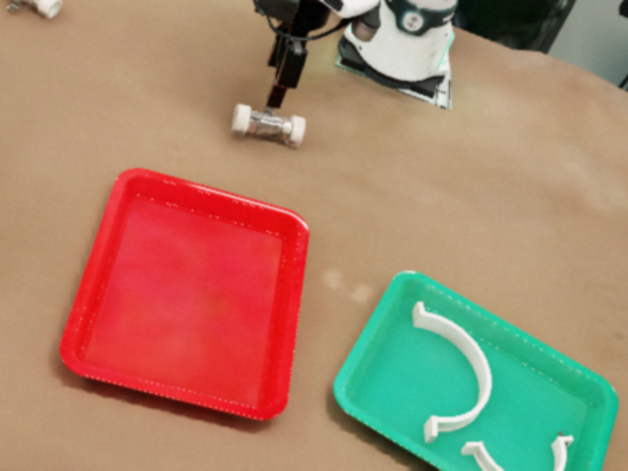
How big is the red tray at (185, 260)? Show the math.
Actual size ≈ 26.6 cm
Opposite edges: (86, 265), (298, 319)
Size in the image = √((298 − 86)² + (319 − 265)²) = 219 px
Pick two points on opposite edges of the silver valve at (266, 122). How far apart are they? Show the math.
Actual size ≈ 10.9 cm
Opposite edges: (233, 116), (304, 130)
Size in the image = √((304 − 233)² + (130 − 116)²) = 72 px
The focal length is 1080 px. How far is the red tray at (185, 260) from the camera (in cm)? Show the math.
Depth = focal length × actual size ÷ size in the image = 1080 × 26.6 ÷ 219 = 131.2 cm
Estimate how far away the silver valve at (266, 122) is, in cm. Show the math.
Depth = focal length × actual size ÷ size in the image = 1080 × 10.9 ÷ 72 = 163.5 cm
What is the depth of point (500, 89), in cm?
189.7
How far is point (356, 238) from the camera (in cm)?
151.7
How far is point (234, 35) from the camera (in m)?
1.77
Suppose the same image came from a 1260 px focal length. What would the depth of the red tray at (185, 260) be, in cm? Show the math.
Depth = focal length × actual size ÷ size in the image = 1260 × 26.6 ÷ 219 = 153.0 cm
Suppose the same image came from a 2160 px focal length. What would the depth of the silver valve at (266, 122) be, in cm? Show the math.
Depth = focal length × actual size ÷ size in the image = 2160 × 10.9 ÷ 72 = 327.0 cm
